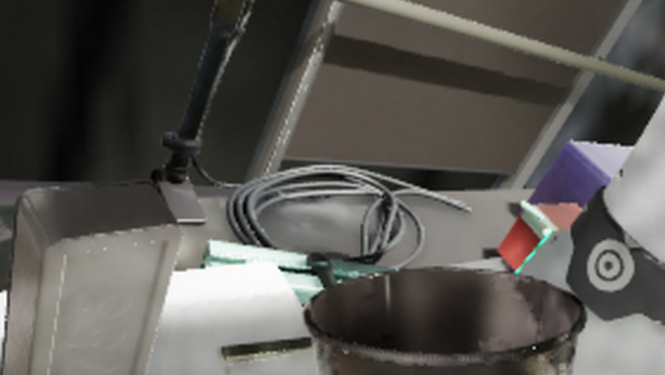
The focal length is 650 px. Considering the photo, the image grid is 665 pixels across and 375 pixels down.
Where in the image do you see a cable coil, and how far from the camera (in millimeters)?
(260, 239), 558 millimeters

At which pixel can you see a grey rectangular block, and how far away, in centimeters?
(107,244), 24.6 centimeters

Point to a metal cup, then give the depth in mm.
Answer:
(404,359), 131 mm

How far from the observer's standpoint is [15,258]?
0.262 metres

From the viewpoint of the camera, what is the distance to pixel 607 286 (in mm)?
390

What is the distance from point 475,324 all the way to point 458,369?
0.219 feet

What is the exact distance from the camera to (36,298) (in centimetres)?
24.7

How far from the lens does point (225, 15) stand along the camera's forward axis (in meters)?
0.506

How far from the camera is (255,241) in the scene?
1.802ft

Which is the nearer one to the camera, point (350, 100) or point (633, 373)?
point (633, 373)

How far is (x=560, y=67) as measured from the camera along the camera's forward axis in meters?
1.898

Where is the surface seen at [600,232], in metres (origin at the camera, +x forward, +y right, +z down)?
(0.398, 0.172, 0.028)

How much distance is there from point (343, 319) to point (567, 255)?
29.2cm

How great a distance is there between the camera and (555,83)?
193.8cm

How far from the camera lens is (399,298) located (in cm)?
19.6

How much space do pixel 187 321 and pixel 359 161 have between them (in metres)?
1.381

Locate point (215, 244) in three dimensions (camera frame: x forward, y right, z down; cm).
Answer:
(46.7, -7.8, 4.0)

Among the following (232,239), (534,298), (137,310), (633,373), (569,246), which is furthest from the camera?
(232,239)

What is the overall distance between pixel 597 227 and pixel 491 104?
151.3 cm

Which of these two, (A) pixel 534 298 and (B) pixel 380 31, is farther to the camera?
(B) pixel 380 31
